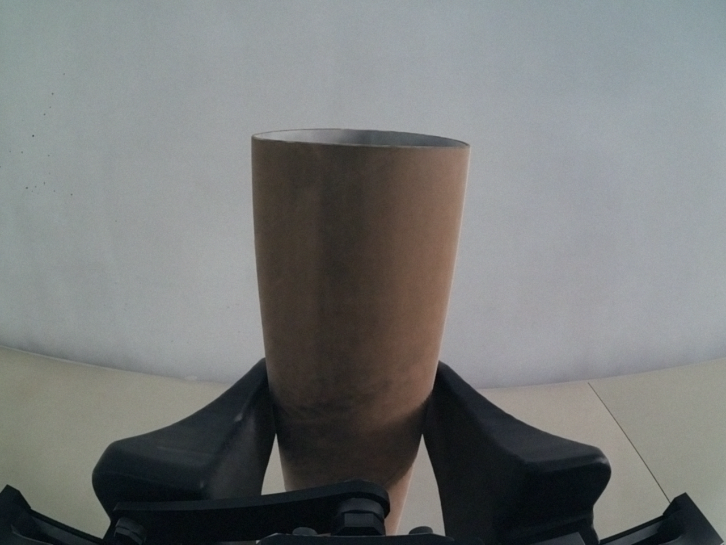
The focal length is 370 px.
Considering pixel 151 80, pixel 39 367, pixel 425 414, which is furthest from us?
pixel 39 367

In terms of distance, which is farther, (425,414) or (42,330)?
(42,330)

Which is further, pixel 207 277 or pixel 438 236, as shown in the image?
pixel 207 277

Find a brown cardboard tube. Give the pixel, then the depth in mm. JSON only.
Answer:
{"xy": [372, 193], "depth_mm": 62}

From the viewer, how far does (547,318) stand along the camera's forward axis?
1.406 ft

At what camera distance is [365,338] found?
0.075m

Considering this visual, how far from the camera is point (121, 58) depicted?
29.2cm

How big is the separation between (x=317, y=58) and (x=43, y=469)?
1.774ft

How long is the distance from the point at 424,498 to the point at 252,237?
1.058ft

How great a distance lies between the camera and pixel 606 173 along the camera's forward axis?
1.157 ft

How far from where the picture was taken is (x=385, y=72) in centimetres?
31.5

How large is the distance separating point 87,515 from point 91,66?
0.477m

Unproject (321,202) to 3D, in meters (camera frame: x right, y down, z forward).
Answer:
(-0.007, -0.012, 0.064)

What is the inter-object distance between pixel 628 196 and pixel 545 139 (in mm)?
140

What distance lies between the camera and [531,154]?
1.138ft

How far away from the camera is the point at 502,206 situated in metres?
0.370

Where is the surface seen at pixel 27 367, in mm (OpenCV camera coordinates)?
(-549, 155, 417)

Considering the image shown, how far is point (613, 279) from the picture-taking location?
408 mm
